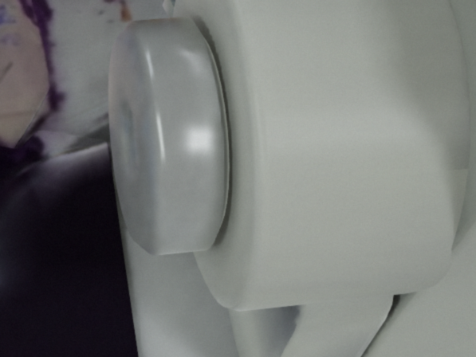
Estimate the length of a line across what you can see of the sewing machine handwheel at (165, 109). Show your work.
Physical span ≈ 6.4 cm
Edge pixels: (157, 19), (180, 252)
Span in pixels = √((180 − 157)² + (252 − 19)²) = 234 px
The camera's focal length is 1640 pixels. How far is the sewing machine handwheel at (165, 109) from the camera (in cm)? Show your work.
Depth = focal length × physical span / span in pixels = 1640 × 6.4 / 234 = 44.9 cm
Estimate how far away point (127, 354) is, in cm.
54.1
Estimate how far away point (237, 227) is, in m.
0.436
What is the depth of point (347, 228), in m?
0.424
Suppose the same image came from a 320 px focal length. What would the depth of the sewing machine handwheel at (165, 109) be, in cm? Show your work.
Depth = focal length × physical span / span in pixels = 320 × 6.4 / 234 = 8.8 cm
